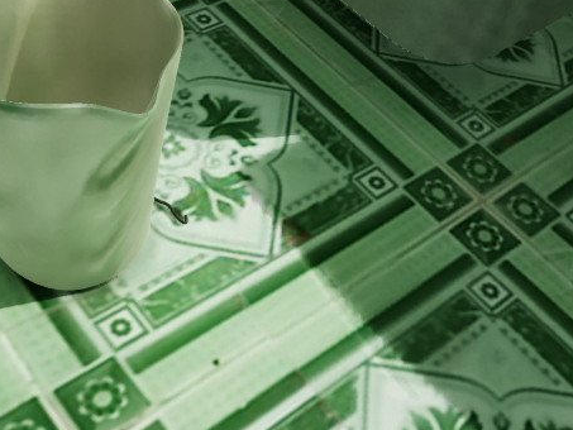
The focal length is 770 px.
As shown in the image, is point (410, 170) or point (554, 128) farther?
point (554, 128)

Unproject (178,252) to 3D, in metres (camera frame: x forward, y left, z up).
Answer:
(0.466, 0.065, -0.023)

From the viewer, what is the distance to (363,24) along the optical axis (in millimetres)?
632

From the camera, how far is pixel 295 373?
42.7cm

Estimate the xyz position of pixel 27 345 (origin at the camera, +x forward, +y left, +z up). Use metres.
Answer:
(0.413, 0.139, -0.070)

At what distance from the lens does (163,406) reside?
404mm

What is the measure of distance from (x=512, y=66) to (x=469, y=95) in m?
0.059

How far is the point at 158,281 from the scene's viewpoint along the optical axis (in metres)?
0.451

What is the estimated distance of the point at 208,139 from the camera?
52.7 cm

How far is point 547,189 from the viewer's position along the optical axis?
1.793ft

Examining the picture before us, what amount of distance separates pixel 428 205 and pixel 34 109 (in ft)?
0.941

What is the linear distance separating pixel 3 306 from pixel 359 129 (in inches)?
10.66

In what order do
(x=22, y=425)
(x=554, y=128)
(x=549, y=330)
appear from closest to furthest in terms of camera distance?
(x=22, y=425)
(x=549, y=330)
(x=554, y=128)

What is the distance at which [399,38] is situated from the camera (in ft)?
1.714

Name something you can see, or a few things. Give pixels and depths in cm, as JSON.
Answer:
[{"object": "plastic pitcher", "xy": [81, 92], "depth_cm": 44.6}]

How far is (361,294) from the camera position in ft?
1.532

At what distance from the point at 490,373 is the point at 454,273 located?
6.9 centimetres

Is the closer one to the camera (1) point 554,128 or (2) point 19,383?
(2) point 19,383
